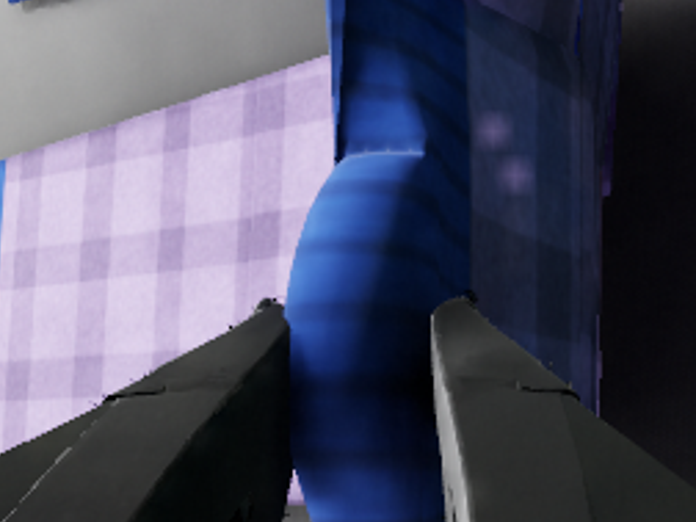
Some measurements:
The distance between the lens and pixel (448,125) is 19.1 cm.
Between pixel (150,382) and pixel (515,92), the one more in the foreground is pixel (150,382).
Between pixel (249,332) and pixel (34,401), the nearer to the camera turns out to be pixel (249,332).
